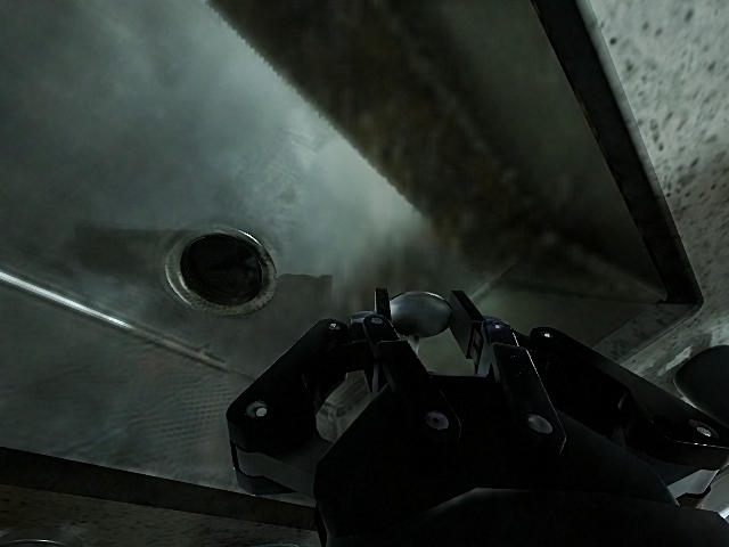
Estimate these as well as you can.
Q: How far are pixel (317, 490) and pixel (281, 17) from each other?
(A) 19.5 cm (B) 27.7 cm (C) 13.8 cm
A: B
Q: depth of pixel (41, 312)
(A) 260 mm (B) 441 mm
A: A
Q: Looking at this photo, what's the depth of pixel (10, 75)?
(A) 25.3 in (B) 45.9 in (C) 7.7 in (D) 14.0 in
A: C
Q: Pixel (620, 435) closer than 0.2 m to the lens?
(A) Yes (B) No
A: A
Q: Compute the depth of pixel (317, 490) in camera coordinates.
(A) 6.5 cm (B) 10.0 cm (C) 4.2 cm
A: A
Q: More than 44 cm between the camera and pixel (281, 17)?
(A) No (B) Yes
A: A
